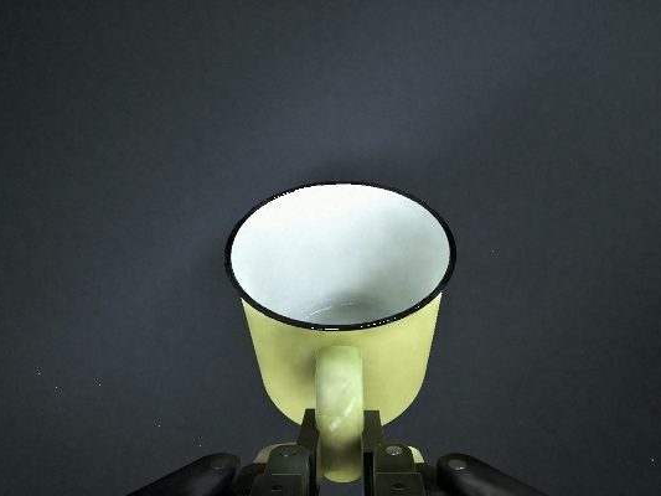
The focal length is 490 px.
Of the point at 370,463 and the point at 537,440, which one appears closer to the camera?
the point at 370,463

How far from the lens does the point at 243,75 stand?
0.287 meters

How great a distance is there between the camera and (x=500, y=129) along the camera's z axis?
0.283 meters

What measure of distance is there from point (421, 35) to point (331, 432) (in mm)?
226

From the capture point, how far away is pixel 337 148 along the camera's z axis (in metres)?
0.288

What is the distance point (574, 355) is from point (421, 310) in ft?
0.539

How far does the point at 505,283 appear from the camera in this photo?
0.947 ft

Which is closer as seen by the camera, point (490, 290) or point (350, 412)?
point (350, 412)

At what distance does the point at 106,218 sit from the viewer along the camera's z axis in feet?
0.975

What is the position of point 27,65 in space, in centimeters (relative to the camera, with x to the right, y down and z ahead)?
(-17.7, -10.7, 29.3)

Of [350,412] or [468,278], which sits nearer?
[350,412]

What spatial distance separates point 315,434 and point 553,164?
0.215 m

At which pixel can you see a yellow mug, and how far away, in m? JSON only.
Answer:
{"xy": [368, 288], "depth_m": 0.274}

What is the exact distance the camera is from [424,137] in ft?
0.935

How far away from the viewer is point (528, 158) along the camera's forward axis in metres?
0.283

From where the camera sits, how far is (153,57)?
0.289 metres

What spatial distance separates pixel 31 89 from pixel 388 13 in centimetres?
21.4

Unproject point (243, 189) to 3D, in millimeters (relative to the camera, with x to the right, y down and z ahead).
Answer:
(-51, -35, 292)
